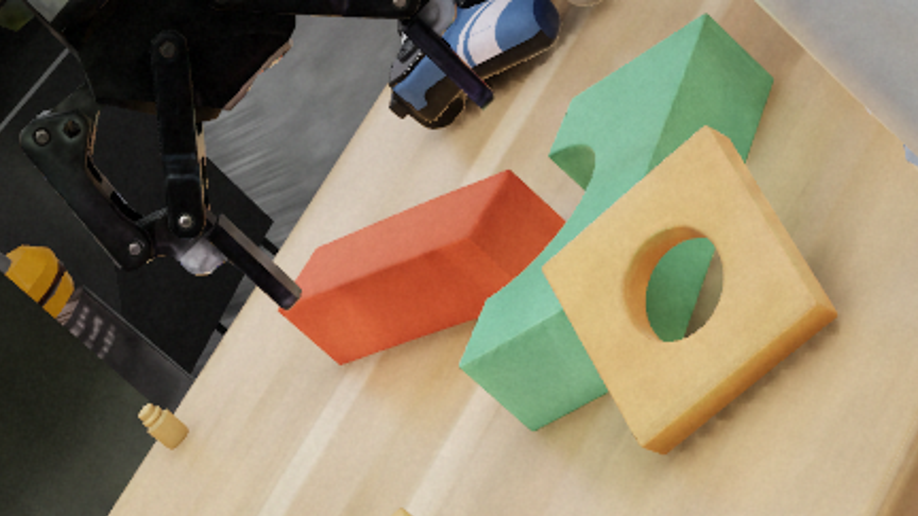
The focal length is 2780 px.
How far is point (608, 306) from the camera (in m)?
0.91
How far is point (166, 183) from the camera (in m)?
0.91
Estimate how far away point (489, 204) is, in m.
1.07
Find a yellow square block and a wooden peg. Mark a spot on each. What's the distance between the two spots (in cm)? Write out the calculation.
Yellow square block: pixel (702, 168), depth ≈ 89.7 cm
Wooden peg: pixel (158, 421), depth ≈ 130.2 cm
Difference across the image ≈ 22.1 cm
Depth difference = 130.2 − 89.7 = 40.5 cm
Distance = √(difference across the image² + depth difference²) = √(22.1² + 40.5²) = 46.1 cm
